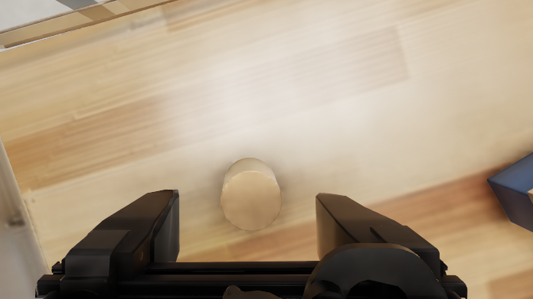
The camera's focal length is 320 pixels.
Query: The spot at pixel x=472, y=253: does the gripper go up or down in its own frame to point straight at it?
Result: down
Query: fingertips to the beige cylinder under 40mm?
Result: yes
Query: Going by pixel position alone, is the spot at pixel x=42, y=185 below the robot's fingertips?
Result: no
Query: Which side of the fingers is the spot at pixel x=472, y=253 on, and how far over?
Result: right 125mm
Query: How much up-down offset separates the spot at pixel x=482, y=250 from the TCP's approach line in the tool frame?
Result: down 39mm
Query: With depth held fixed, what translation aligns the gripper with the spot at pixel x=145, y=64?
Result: left 54mm / up 62mm
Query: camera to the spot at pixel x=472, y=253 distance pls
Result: approximately 178mm
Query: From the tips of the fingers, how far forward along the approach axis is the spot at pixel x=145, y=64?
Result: approximately 54mm
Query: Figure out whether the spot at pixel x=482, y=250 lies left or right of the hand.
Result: right
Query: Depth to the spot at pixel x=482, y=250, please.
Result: approximately 178mm
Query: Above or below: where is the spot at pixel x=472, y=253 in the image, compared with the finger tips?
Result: below
